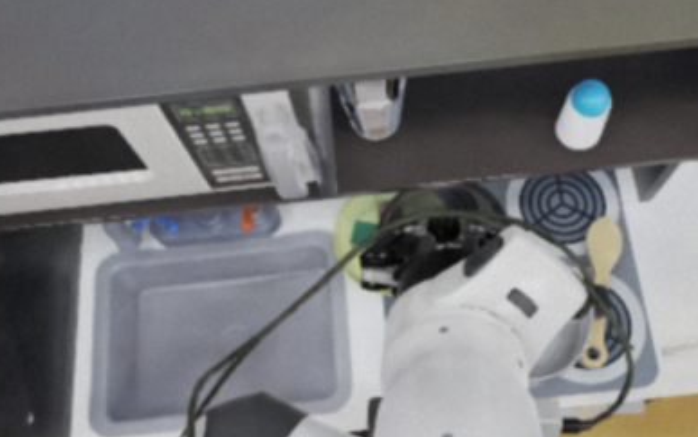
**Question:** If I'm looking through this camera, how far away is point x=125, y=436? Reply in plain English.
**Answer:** I'd estimate 711 mm.

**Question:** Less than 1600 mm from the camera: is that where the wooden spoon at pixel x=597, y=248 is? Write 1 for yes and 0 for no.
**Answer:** 1

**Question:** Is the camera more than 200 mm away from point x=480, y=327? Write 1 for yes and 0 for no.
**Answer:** 1

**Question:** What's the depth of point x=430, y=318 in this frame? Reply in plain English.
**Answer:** Roughly 411 mm from the viewpoint.

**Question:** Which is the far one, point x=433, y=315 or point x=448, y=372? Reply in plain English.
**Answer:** Point x=433, y=315 is the more distant one.

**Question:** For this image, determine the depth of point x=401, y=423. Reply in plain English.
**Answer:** Around 345 mm.

